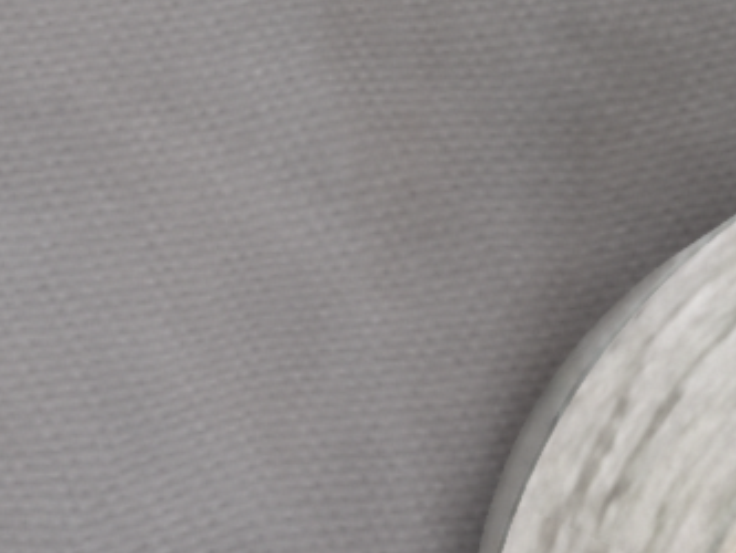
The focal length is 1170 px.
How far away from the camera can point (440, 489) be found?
0.155m

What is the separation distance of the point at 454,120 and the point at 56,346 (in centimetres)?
6.1

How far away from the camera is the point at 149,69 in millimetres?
162

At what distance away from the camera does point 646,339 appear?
10.7 cm

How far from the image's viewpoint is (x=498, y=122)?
15.8 cm

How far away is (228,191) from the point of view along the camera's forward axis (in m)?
0.160

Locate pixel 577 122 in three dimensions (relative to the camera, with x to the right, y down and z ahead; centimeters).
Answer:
(2.9, -2.1, 15.7)

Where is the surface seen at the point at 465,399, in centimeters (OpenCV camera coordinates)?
(1.3, 1.6, 15.5)

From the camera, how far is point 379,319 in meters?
0.157

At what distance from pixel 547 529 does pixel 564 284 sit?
5.5cm

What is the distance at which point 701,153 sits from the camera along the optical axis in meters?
0.156

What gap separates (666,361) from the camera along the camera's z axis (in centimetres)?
10.7

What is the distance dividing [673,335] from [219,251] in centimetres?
7.2

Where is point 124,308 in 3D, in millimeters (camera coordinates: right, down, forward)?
(-33, 4, 161)

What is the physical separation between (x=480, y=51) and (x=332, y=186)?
2.8 cm

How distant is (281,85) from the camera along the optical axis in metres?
0.161

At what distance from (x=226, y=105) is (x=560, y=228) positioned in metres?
0.049

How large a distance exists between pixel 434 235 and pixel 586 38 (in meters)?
0.035
